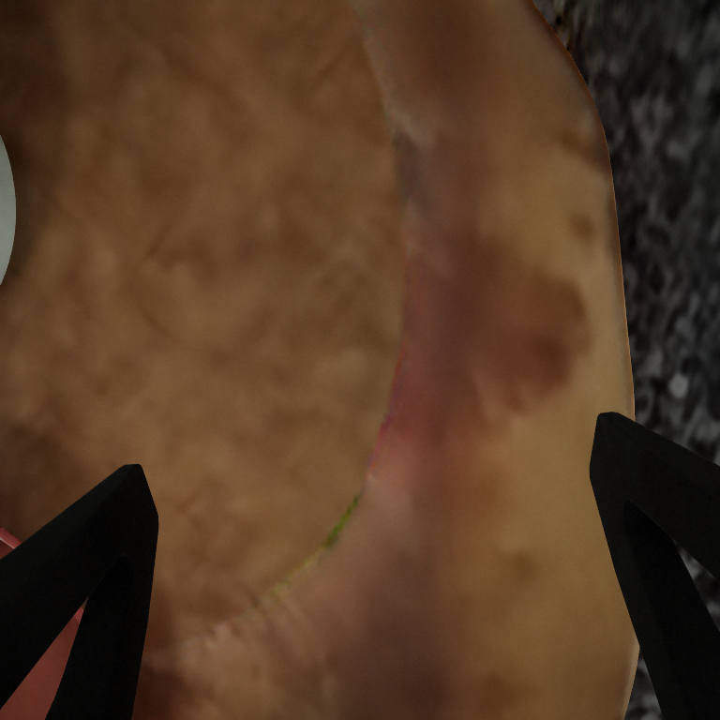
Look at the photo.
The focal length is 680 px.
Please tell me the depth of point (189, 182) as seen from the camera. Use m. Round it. approximately 0.24 metres
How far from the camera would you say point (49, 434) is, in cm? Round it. approximately 26 centimetres
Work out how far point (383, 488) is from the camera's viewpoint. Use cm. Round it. approximately 23 centimetres
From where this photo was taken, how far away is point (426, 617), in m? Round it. approximately 0.23 metres
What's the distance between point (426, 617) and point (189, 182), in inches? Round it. approximately 7 inches
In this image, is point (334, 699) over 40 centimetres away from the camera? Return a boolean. false
